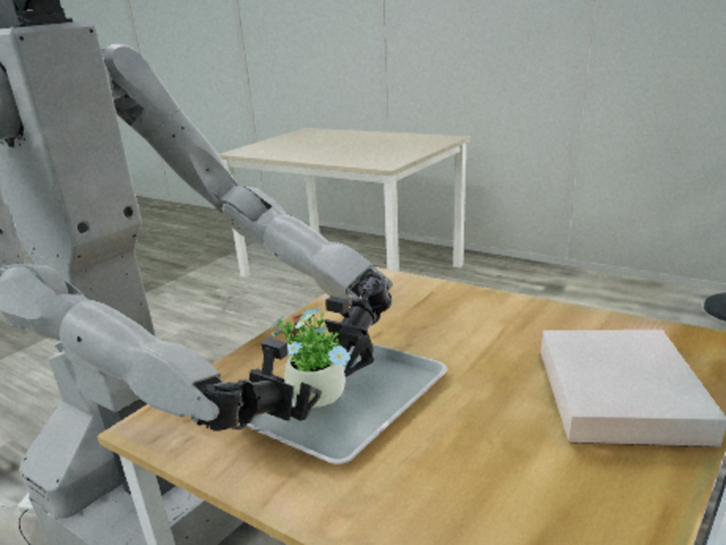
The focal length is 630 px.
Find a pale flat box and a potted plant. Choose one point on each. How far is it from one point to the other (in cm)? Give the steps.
Pale flat box: at (638, 370), depth ≈ 118.5 cm
Potted plant: at (313, 351), depth ≈ 119.8 cm
Difference in the image plane ≈ 61.6 cm
Depth difference = 119.8 - 118.5 = 1.3 cm
Straight-line distance = sqrt(difference in the image plane^2 + depth difference^2) = sqrt(61.6^2 + 1.3^2) = 61.6 cm
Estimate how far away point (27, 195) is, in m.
1.39
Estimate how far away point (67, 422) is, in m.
1.86
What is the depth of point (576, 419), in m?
1.08
